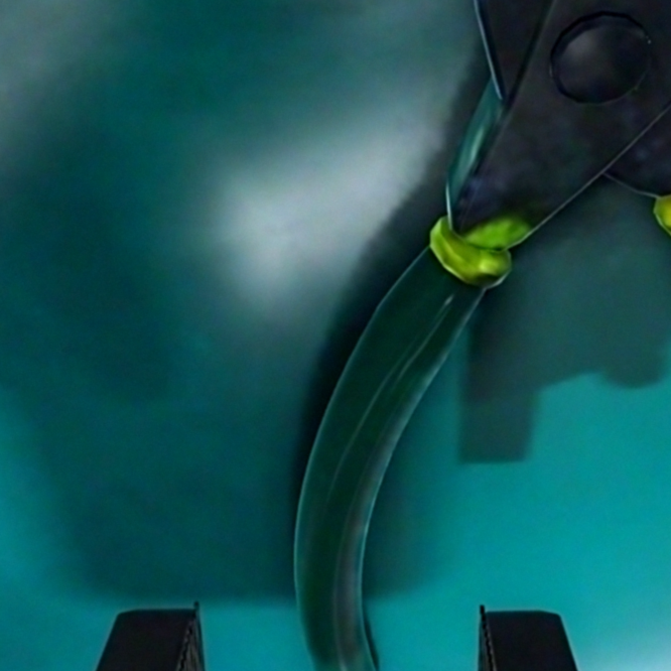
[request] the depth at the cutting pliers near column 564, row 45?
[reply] The camera sees the cutting pliers near column 564, row 45 at a depth of 9.1 cm.
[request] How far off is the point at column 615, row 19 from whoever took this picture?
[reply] The picture puts the point at column 615, row 19 at a depth of 8.9 cm.
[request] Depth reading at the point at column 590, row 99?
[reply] From where the picture was taken, the point at column 590, row 99 is about 9.4 cm away.
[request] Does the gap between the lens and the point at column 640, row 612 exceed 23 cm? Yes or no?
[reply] No.
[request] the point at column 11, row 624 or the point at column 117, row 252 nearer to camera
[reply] Of the point at column 11, row 624 and the point at column 117, row 252, the shallower in depth is the point at column 117, row 252.
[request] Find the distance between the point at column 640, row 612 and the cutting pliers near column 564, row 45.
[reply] The cutting pliers near column 564, row 45 lie at a distance from the point at column 640, row 612 of about 10.5 cm.
